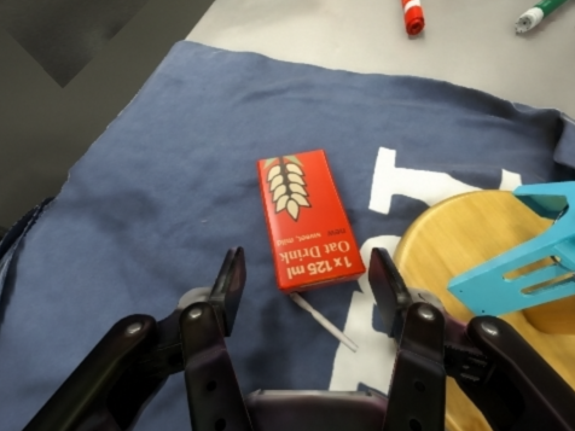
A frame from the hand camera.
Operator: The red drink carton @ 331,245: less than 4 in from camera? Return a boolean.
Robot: false
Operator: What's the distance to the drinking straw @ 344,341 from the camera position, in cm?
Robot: It's about 14.9 cm away.
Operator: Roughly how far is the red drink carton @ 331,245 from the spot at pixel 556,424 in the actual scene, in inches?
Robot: Estimated: 3.9 in.
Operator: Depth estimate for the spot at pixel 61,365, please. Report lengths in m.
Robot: 0.157 m or so.
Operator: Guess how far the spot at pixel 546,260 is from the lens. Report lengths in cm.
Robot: I'd say 14.8 cm.
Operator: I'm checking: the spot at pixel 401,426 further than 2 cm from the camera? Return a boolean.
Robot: true
